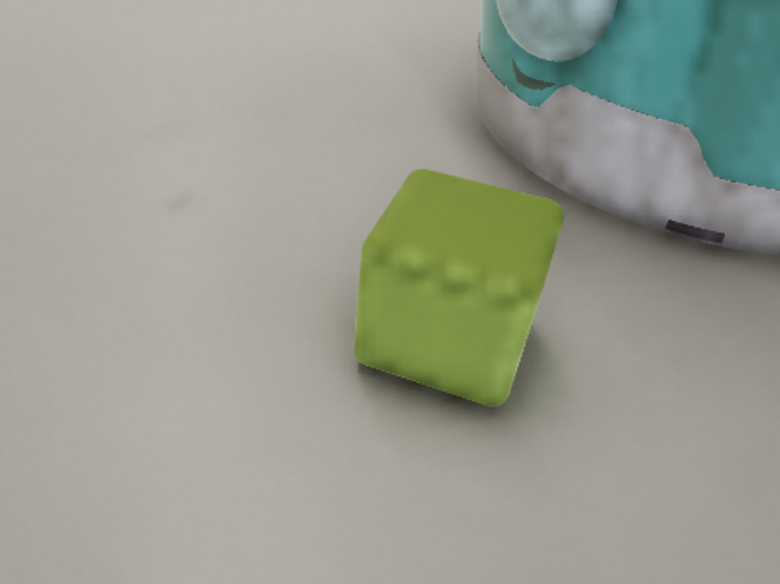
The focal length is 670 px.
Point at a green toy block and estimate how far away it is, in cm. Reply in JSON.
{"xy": [474, 266], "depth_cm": 9.4}
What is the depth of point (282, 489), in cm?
9.7
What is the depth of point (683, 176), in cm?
13.6
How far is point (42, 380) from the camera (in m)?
0.110
